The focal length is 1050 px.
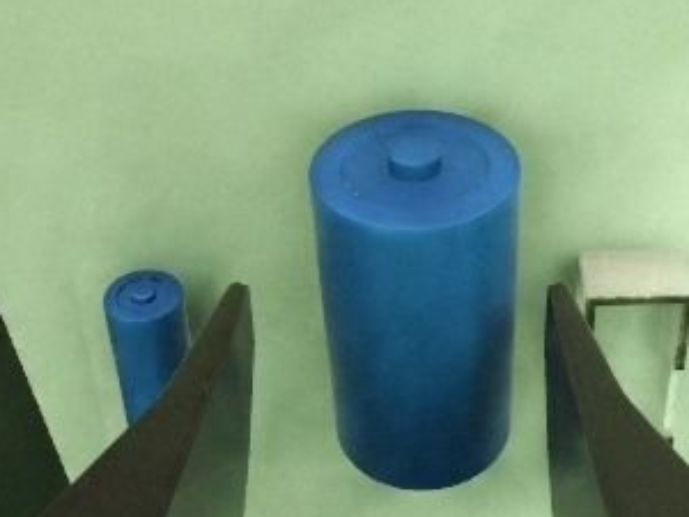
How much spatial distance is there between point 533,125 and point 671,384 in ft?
0.193

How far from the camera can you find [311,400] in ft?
0.713

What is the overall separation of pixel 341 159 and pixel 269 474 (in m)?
0.097

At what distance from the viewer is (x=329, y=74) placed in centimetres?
16.9

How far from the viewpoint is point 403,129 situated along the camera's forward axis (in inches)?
6.61

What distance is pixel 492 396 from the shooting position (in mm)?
174

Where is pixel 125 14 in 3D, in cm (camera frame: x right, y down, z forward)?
(-3.4, -3.8, 16.5)

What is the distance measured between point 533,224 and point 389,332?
4.0cm

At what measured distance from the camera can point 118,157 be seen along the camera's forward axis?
0.598ft

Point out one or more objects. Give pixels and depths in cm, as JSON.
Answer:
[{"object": "thick blue cylinder", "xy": [391, 352], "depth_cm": 16.2}]

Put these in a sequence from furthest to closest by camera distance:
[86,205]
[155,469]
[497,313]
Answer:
[86,205], [497,313], [155,469]

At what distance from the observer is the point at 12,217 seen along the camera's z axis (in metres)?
0.192

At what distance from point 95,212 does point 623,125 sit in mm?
93

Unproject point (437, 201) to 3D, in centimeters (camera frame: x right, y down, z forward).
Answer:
(1.4, -0.8, 15.2)

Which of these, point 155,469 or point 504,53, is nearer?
point 155,469

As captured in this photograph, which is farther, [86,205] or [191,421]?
[86,205]

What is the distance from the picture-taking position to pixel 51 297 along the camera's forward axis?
8.03 inches

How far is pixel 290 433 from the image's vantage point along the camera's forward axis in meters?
0.224
